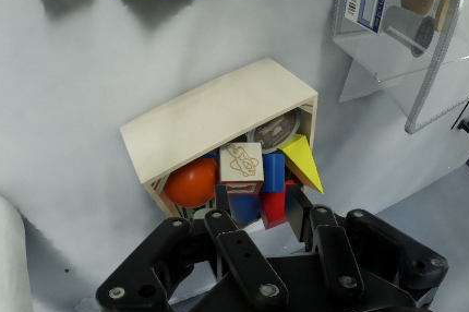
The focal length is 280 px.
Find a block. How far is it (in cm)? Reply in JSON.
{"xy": [237, 178], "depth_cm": 18.7}
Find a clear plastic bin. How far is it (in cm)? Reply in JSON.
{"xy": [437, 56], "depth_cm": 11.3}
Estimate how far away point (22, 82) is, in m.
0.127
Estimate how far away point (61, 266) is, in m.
0.273
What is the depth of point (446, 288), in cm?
75.6
